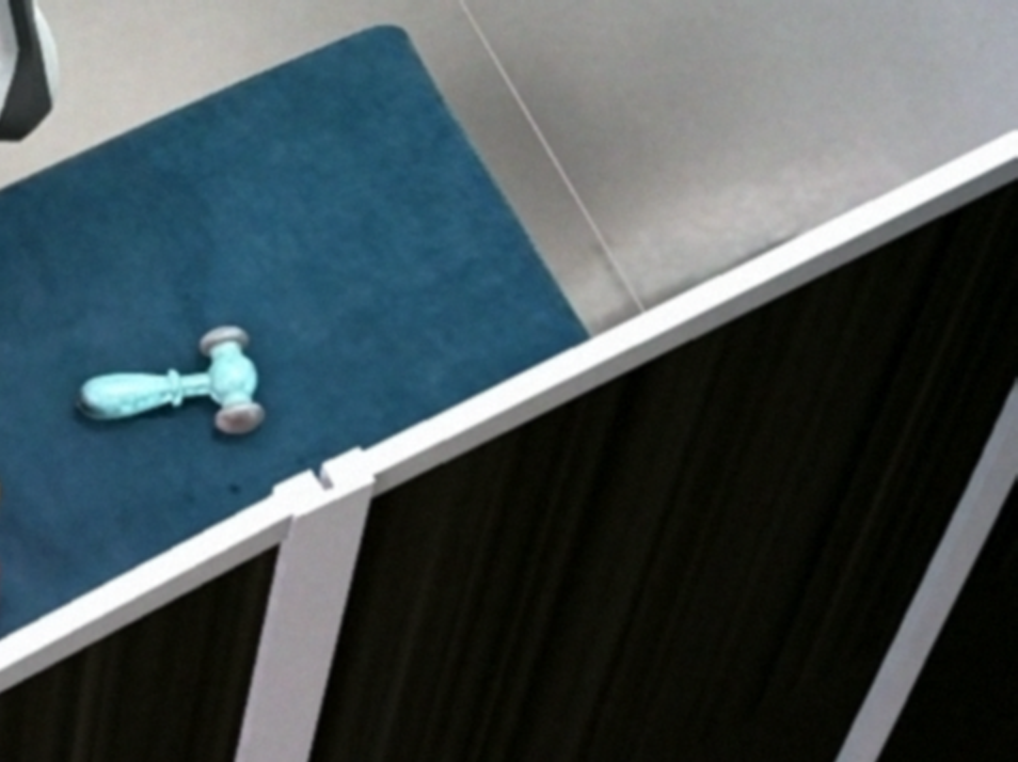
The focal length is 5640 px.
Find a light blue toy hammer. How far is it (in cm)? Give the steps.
Location: (148, 391)
Edges: (87, 414), (256, 374)
Size in the image = √((256 − 87)² + (414 − 374)²) = 174 px
Real size ≈ 12.3 cm
Depth = focal length × real size ÷ size in the image = 5640 × 12.3 ÷ 174 = 398.7 cm
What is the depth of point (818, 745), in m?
3.696
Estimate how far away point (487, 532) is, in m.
3.000
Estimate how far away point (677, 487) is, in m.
3.104
